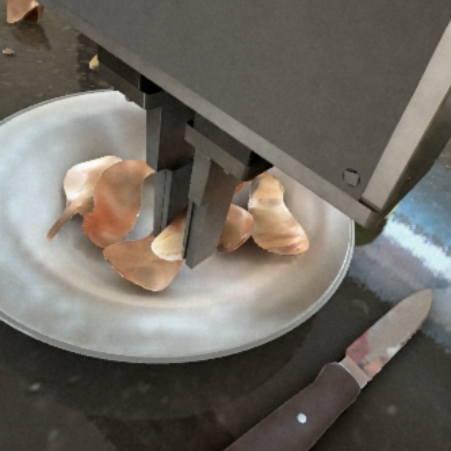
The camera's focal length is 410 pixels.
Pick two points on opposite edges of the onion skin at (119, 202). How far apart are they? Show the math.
Real size ≈ 2.7 cm
Edges: (93, 193), (139, 210)
Size in pixels = √((139 − 93)² + (210 − 193)²) = 49 px
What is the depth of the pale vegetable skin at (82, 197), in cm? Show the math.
Real size ≈ 2.0 cm
Edges: (63, 187), (93, 204)
Size in pixels = √((93 − 63)² + (204 − 187)²) = 34 px
Distance from the camera = focal length × real size ÷ size in pixels = 410 × 2.0 ÷ 34 = 24.1 cm
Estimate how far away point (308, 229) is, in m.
0.251
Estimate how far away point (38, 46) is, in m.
0.389
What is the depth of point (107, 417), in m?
0.173
